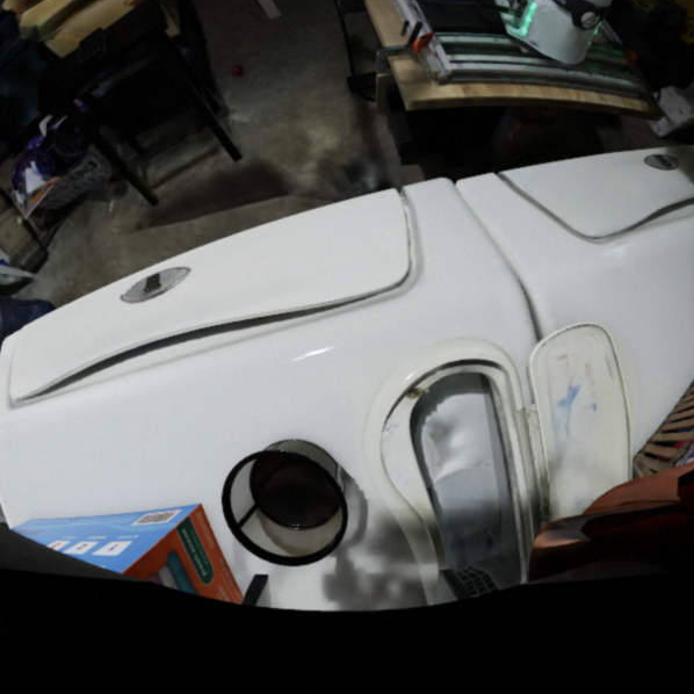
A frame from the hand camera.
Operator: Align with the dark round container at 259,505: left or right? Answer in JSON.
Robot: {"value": "left"}
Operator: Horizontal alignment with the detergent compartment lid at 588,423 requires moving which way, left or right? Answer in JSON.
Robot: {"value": "right"}
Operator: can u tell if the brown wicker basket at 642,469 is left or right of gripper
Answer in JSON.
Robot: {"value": "right"}
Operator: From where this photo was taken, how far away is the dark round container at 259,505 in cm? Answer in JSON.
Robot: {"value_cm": 26.0}
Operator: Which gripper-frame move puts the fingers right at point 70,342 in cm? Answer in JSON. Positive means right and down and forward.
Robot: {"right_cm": -31.8, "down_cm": -14.2, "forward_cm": 15.9}
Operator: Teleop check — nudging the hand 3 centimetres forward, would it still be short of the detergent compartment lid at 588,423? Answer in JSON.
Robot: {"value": true}
